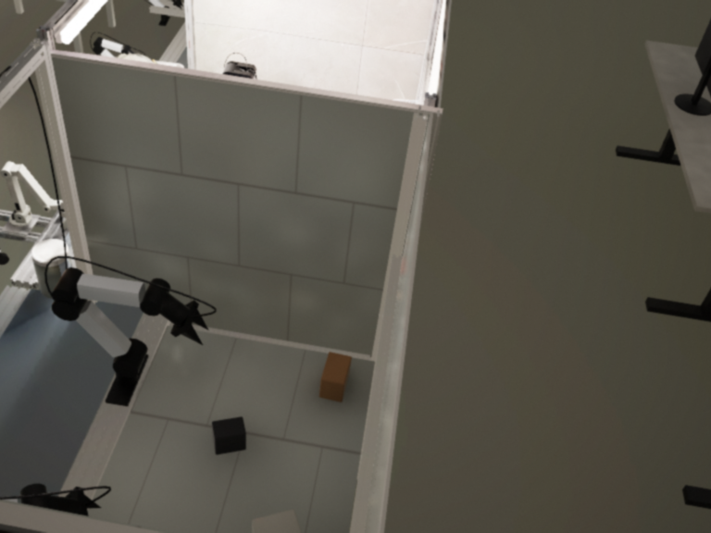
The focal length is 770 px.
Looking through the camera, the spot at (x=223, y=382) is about 8 ft away.
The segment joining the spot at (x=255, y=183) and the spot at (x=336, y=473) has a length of 3 ft.
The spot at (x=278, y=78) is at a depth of 11 ft.
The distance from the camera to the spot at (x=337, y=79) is 11 ft.
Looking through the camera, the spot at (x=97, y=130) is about 7 ft away.
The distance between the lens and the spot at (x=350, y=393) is 8 ft.
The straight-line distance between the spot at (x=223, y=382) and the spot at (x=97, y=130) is 3 ft.
